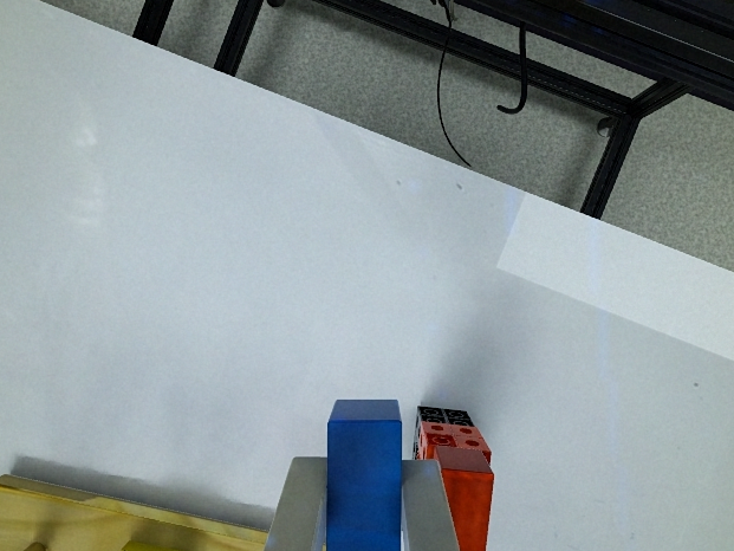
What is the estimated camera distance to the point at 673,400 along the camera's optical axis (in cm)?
31.7

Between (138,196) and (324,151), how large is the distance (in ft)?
0.490

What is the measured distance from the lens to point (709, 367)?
316 mm

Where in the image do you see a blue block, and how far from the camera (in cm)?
[368,488], 15.8 cm

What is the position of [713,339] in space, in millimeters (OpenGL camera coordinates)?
(267, -50, -315)

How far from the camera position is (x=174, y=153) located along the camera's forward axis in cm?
32.6

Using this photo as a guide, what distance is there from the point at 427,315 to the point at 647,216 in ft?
4.210

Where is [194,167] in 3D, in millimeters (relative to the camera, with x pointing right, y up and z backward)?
(-134, 84, -326)

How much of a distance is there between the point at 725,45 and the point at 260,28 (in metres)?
1.307

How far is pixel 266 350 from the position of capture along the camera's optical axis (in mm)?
327

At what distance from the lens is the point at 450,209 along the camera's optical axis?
1.049 feet

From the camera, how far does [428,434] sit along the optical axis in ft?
0.871

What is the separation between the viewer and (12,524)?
31.8 cm

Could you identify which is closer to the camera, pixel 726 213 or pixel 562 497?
pixel 562 497

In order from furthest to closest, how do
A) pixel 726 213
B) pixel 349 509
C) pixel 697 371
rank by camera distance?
pixel 726 213 > pixel 697 371 > pixel 349 509

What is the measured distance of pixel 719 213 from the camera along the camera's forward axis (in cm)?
127.1

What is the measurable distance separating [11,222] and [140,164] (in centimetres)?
11.2

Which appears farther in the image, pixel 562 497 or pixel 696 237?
pixel 696 237
